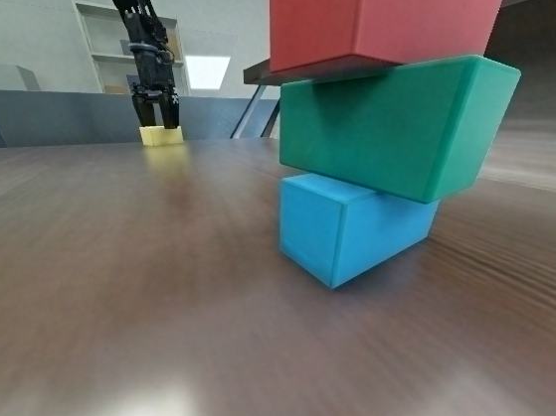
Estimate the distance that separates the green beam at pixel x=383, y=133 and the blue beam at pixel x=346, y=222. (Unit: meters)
0.024 m
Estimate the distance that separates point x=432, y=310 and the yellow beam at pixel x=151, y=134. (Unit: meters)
Around 0.434 m, point to point.
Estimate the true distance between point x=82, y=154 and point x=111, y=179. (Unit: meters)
My estimate is 0.178 m.
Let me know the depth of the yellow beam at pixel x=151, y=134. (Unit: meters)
I'd estimate 0.385 m.
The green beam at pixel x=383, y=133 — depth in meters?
I'd say 0.060 m.
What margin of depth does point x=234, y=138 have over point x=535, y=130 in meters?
0.339 m.
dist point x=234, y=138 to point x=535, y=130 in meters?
Around 0.465 m, point to point.
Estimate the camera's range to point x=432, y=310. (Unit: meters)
Point x=432, y=310 sits about 0.060 m away.
